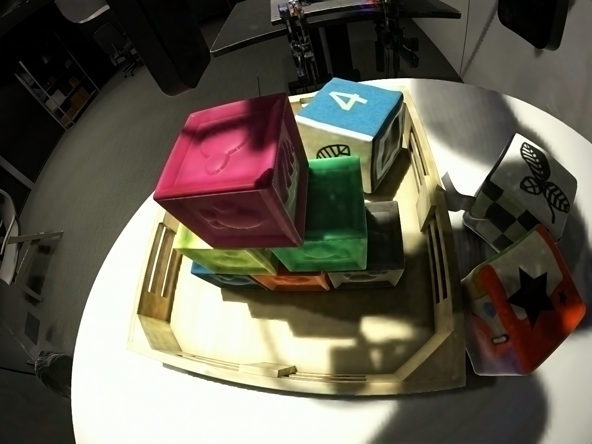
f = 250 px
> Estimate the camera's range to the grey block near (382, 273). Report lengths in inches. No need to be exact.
7 inches
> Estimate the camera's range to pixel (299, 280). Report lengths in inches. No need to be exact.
8 inches
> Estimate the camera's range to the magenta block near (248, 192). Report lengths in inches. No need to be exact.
4 inches
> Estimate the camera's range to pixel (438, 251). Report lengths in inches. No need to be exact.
7 inches
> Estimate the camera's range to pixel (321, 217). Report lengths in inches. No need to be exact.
5 inches
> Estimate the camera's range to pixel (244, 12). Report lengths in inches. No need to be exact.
24 inches
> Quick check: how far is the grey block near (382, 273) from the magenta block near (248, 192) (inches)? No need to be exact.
5 inches
